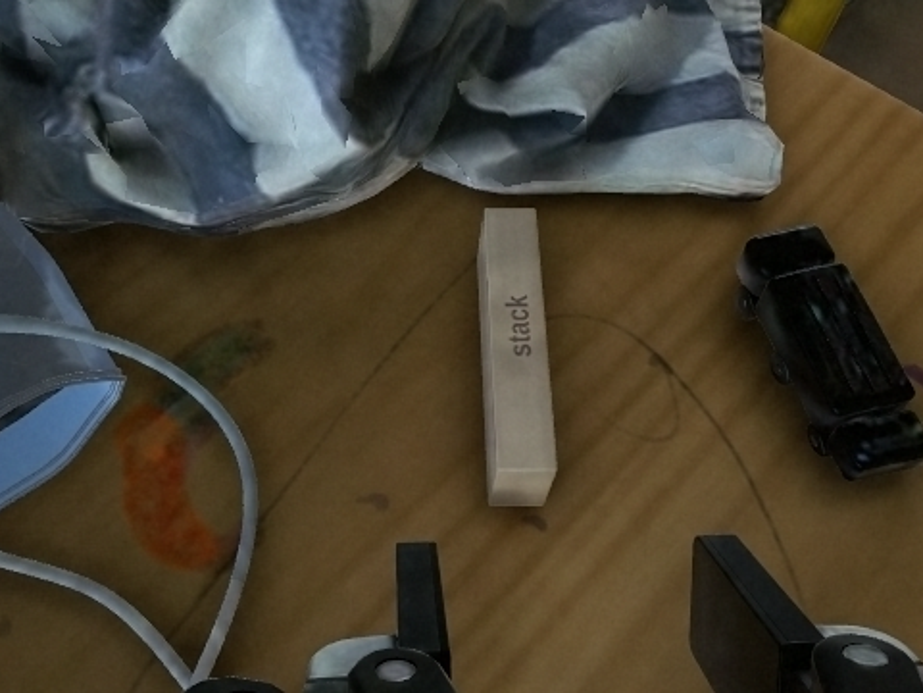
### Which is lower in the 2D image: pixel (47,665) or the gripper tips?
Pixel (47,665)

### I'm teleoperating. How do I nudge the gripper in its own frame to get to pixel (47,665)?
10.9 cm left, 4.4 cm down and 5.2 cm forward

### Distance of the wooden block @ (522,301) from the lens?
24.5 cm

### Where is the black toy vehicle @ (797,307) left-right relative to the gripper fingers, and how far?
7.5 cm right

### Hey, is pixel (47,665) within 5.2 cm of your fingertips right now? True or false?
False

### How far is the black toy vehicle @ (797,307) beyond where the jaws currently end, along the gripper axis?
9.1 cm

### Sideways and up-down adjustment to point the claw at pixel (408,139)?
2.4 cm left and 7.4 cm up

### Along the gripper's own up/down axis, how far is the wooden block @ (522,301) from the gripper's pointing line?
3.4 cm up

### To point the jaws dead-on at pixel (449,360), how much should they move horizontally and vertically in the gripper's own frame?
1.3 cm left and 1.5 cm up

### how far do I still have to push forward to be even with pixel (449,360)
10.5 cm

